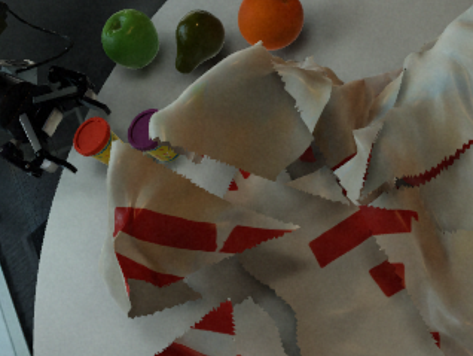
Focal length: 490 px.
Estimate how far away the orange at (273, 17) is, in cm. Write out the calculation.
Actual span ~ 7.7 cm
Edges: (237, 17), (304, 17)
Apparent span = 304 - 237 = 67 px
Distance = focal length * actual span / apparent span = 490 * 7.7 / 67 = 56.3 cm
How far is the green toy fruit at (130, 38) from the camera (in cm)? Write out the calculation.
Actual span ~ 7.7 cm
Edges: (130, 9), (130, 68)
Apparent span = 68 - 9 = 59 px
Distance = focal length * actual span / apparent span = 490 * 7.7 / 59 = 63.9 cm
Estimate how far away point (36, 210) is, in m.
1.81
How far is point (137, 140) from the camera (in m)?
0.57
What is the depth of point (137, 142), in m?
0.57
